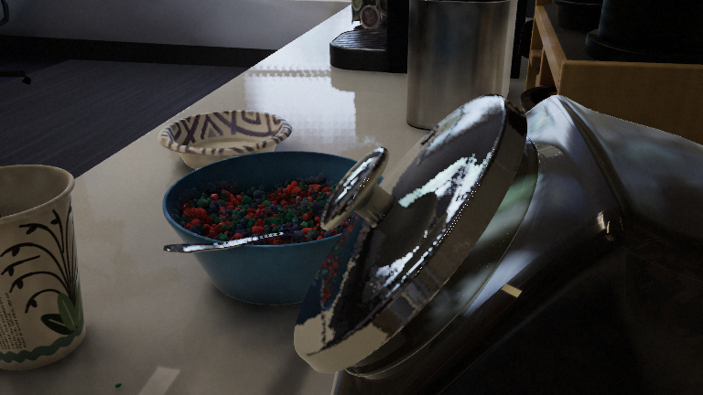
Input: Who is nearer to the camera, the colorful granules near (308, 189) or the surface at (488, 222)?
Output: surface at (488, 222)
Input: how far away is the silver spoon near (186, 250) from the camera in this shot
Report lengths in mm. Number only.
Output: 366
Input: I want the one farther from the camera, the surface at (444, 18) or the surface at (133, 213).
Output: surface at (444, 18)
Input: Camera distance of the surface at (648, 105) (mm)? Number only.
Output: 301
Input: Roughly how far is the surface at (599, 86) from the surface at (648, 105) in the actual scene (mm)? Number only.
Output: 25
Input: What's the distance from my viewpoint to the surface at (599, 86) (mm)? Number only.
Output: 302
